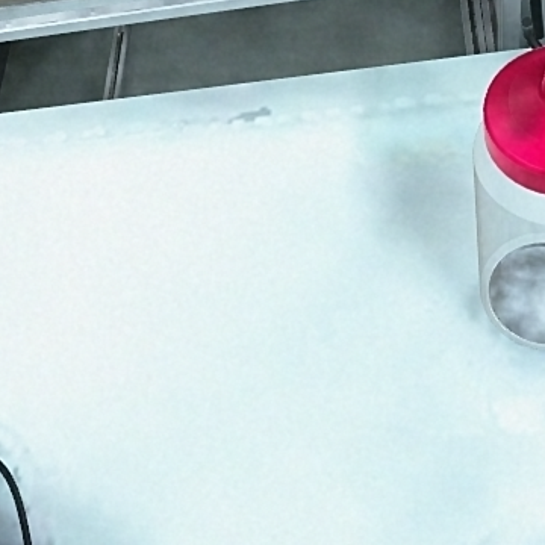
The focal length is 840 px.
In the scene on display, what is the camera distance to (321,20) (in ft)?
4.418

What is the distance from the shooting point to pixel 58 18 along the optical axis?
52.4 centimetres

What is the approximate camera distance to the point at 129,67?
1.400 metres

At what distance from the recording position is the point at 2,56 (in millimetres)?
1447

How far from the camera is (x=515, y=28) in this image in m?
0.511

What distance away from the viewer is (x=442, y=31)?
4.205ft

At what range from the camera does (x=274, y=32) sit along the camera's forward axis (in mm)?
1359

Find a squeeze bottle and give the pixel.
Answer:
(536,286)
